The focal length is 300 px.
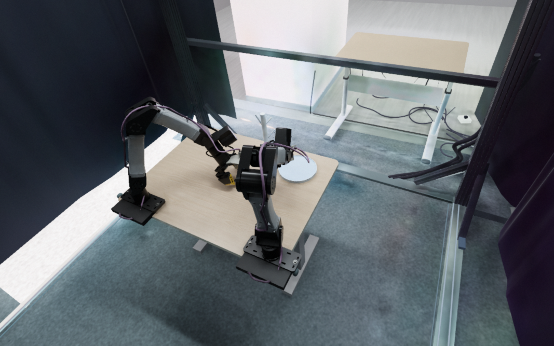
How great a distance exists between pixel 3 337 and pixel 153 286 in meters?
0.739

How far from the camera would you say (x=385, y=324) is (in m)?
1.434

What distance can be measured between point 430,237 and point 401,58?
1187 millimetres

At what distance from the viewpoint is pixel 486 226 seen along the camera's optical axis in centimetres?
176.0

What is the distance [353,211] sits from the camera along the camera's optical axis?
192.3cm

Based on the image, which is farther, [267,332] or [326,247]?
[326,247]

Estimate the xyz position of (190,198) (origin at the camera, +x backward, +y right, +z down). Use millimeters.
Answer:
(-1289, -363, 110)

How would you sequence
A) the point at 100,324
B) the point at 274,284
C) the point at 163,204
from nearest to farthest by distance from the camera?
1. the point at 274,284
2. the point at 163,204
3. the point at 100,324

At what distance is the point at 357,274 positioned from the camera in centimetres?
162.5

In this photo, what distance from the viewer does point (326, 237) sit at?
1807mm

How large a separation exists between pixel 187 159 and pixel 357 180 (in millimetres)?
1185

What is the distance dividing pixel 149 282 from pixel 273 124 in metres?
1.580

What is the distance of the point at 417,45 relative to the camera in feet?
7.109

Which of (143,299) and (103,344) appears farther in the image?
(143,299)

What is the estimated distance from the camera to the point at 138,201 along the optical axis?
125.2cm

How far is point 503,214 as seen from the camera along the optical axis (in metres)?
1.809

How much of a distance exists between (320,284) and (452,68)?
1545mm

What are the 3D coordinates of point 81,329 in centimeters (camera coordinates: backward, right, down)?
(-155.1, -98.3, 78.5)

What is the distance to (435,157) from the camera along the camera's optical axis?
221.1 centimetres

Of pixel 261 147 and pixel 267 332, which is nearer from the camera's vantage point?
pixel 261 147

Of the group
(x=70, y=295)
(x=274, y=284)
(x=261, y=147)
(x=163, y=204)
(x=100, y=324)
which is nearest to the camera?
(x=261, y=147)

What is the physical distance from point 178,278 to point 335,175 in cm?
121.4

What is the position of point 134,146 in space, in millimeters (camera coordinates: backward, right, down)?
(-1101, -514, -95)
